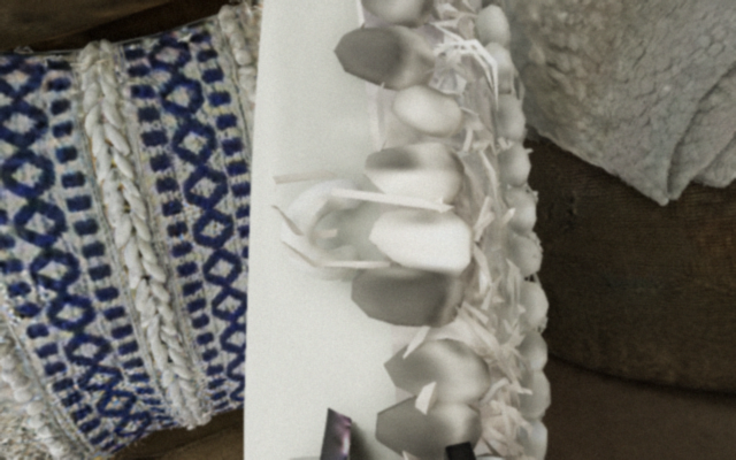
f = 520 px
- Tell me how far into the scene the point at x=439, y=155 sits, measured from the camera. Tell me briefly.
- The depth of the point at x=439, y=155 is 145 mm.
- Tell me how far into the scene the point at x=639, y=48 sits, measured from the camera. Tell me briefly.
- The depth of the point at x=639, y=48 is 413 mm.
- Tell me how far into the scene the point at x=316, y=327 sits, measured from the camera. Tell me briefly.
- The depth of the point at x=316, y=327 is 160 mm.
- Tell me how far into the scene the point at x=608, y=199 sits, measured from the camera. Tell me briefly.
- The depth of the point at x=608, y=199 is 535 mm.
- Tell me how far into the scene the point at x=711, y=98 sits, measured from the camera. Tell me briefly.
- The depth of the point at x=711, y=98 is 418 mm.
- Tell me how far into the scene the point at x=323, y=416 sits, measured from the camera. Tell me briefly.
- The depth of the point at x=323, y=416 is 156 mm.
